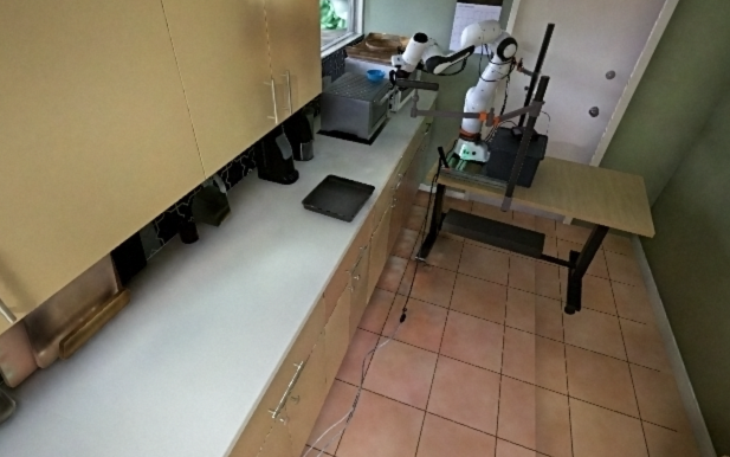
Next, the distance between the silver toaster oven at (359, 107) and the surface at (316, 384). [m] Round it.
approx. 1.4 meters

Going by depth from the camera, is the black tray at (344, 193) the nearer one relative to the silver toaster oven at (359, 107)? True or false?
true

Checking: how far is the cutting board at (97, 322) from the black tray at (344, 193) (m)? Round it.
approx. 1.1 meters

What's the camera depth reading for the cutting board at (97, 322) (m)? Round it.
approx. 1.1 meters

